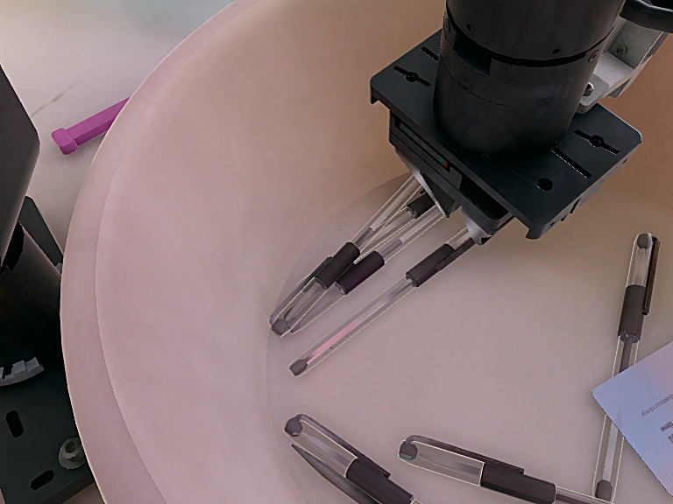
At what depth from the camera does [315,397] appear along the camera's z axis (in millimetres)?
300

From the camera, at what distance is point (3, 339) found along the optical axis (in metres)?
0.281

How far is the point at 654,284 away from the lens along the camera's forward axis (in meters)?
0.319

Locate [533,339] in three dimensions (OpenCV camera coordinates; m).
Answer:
(0.101, 0.045, 0.307)

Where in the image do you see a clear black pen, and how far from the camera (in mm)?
(307,434), 277 mm

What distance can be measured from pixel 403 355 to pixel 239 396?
0.090 metres

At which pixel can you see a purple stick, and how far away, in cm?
(102, 120), 44.6 cm

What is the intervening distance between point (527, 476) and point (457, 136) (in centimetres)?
14.8

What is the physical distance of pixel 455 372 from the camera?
30.0 cm

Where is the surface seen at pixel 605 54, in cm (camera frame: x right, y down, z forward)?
(12.5, -9.2, 27.9)

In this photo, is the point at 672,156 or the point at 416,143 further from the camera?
the point at 672,156

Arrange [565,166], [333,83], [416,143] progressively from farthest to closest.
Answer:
[333,83], [416,143], [565,166]

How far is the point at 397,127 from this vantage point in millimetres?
265

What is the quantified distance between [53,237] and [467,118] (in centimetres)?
26.2

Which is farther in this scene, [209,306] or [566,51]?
[209,306]

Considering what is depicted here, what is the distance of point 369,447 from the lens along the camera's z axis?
0.923ft

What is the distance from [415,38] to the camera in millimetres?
333

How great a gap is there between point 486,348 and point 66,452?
20.6 cm

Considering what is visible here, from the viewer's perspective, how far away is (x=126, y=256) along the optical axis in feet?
0.681
